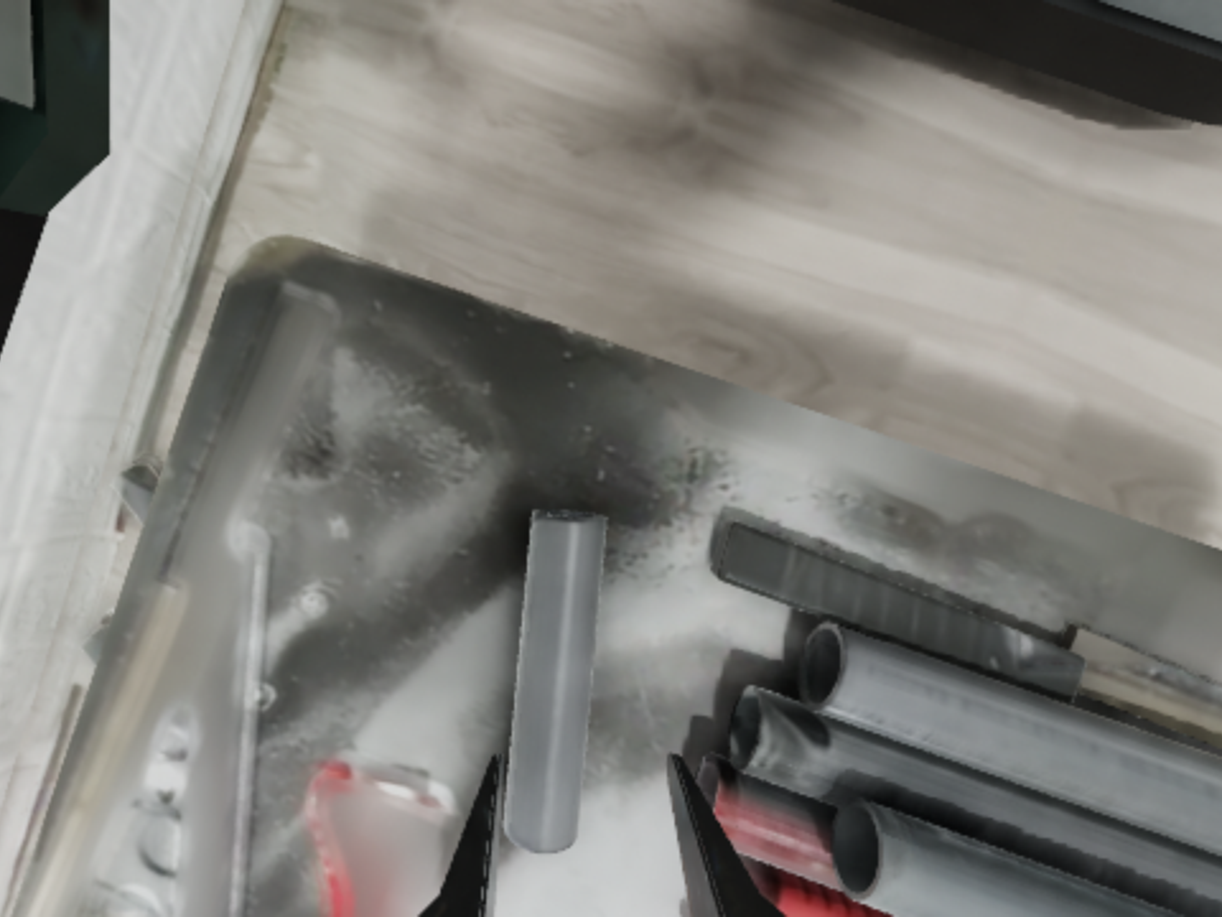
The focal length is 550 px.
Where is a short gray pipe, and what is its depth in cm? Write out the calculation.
Position in the image: (571, 638)
Edges: (538, 852), (570, 512)
Apparent span = sqrt((570 - 538)**2 + (852 - 512)**2) = 342 px
Actual span ~ 9.2 cm
Distance = focal length * actual span / apparent span = 550 * 9.2 / 342 = 14.8 cm
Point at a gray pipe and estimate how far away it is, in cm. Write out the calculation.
Position in the image: (986, 732)
Edges: (1059, 799), (1089, 712)
Apparent span = sqrt((1089 - 1059)**2 + (799 - 712)**2) = 92 px
Actual span ~ 2.4 cm
Distance = focal length * actual span / apparent span = 550 * 2.4 / 92 = 14.3 cm
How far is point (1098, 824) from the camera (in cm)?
14.2
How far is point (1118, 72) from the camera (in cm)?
32.4
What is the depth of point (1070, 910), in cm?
12.3
